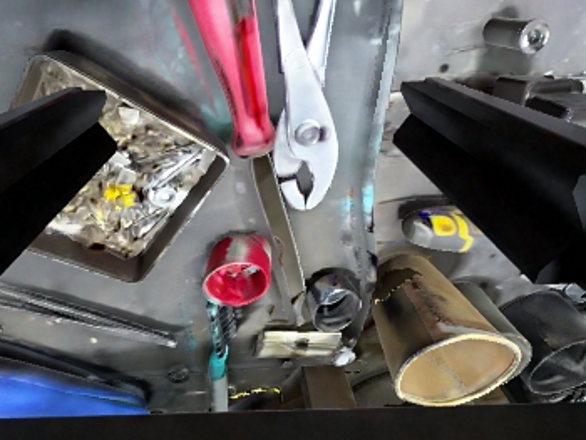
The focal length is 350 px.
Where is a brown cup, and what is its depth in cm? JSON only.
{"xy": [447, 352], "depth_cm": 24.9}
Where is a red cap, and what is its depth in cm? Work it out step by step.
Location: (238, 288)
Opposite edges: (236, 234), (236, 306)
Size in pixels = 306 - 234 = 72 px
Physical size ≈ 4.7 cm
Depth = focal length · physical size / size in pixels = 350 · 4.7 / 72 = 22.8 cm
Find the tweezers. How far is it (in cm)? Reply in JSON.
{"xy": [101, 323], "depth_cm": 25.0}
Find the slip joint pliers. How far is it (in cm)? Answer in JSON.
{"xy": [300, 62], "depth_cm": 17.1}
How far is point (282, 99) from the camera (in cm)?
19.0
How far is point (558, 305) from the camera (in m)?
0.289
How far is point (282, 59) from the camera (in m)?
0.170
